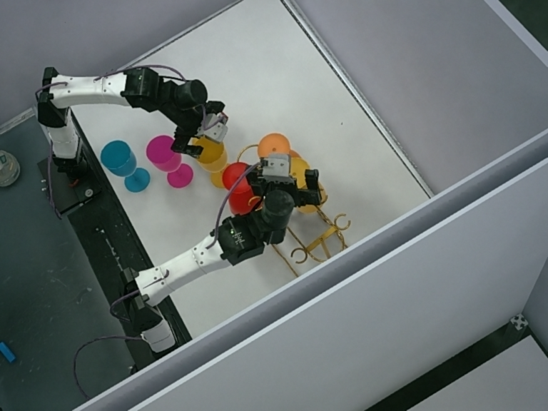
### Would a 0.2 metres slot accommodate the blue wine glass located at (113,150) widthwise?
yes

### Given the blue wine glass located at (113,150) and the gold wine glass rack located at (325,236), return the one farther from the camera.
blue wine glass

